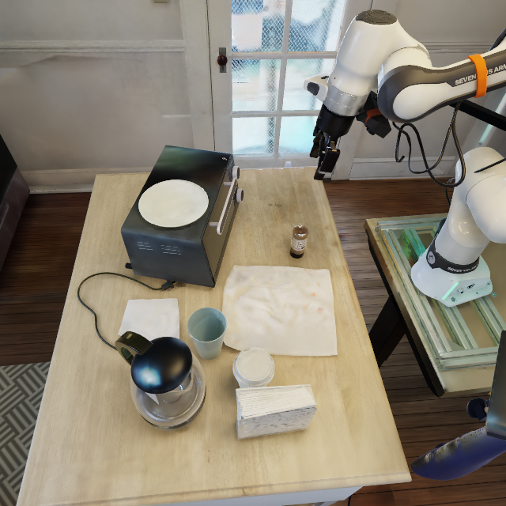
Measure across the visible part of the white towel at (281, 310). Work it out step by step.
Actual size: about 30.2 cm
Endpoints: (222, 309), (334, 311)
Size in the image = sqrt((334 - 222)^2 + (311 - 309)^2) = 112 px
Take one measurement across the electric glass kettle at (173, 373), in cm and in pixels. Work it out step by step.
Actual size: about 14.1 cm
Endpoints: (130, 387), (200, 365)
Size in the image = sqrt((200 - 130)^2 + (387 - 365)^2) = 73 px
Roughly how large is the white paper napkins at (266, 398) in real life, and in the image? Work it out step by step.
Actual size: about 14.6 cm
Endpoints: (237, 404), (312, 391)
Size in the image = sqrt((312 - 237)^2 + (404 - 391)^2) = 76 px
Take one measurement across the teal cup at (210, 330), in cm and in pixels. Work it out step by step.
Actual size: about 8.4 cm
Endpoints: (192, 340), (226, 323)
Size in the image = sqrt((226 - 192)^2 + (340 - 323)^2) = 38 px
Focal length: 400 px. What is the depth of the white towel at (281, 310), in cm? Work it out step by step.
Depth = focal length * actual size / size in the image = 400 * 30.2 / 112 = 107.9 cm
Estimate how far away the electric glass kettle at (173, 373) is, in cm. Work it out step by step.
Depth = focal length * actual size / size in the image = 400 * 14.1 / 73 = 77.3 cm
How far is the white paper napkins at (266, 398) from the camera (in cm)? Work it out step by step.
Depth = focal length * actual size / size in the image = 400 * 14.6 / 76 = 76.8 cm
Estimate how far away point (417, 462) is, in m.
0.956
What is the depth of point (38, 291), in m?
2.139
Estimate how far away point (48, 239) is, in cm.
236.9
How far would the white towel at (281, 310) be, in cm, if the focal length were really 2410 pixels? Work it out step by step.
Depth = focal length * actual size / size in the image = 2410 * 30.2 / 112 = 649.8 cm
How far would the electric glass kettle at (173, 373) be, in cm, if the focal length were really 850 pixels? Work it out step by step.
Depth = focal length * actual size / size in the image = 850 * 14.1 / 73 = 164.2 cm
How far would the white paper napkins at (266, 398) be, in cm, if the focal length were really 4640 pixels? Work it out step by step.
Depth = focal length * actual size / size in the image = 4640 * 14.6 / 76 = 891.4 cm
